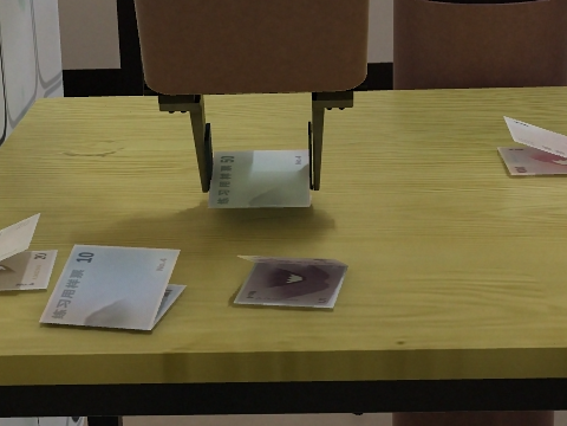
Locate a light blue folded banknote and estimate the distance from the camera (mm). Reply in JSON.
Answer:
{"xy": [148, 295], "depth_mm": 775}

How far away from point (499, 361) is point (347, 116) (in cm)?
49.3

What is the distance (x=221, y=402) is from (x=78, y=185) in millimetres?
294

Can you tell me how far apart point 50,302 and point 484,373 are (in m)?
0.247

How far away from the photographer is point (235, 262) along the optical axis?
2.812 feet

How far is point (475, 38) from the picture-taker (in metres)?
1.294

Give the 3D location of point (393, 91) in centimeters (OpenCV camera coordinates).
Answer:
(10.2, -11.2, 127.2)

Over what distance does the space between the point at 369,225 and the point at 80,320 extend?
23.5 centimetres

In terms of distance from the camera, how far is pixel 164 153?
3.593 feet

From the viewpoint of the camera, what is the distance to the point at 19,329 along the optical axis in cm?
76.4

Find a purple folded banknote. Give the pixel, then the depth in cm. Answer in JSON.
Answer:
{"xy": [264, 282], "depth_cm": 81.6}

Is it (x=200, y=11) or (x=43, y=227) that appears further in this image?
(x=43, y=227)

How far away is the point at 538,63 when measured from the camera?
1.312m

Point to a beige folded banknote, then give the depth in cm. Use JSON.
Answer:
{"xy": [1, 271], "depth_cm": 84.4}

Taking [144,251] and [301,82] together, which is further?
[301,82]

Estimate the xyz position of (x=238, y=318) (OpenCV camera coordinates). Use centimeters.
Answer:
(-2.6, 6.0, 77.1)

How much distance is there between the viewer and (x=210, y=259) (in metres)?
0.862

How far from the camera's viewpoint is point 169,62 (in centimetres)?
86.2

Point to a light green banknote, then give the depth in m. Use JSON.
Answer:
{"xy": [279, 182], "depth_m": 0.929}

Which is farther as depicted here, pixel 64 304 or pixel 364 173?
pixel 364 173

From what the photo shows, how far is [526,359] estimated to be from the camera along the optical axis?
28.65 inches
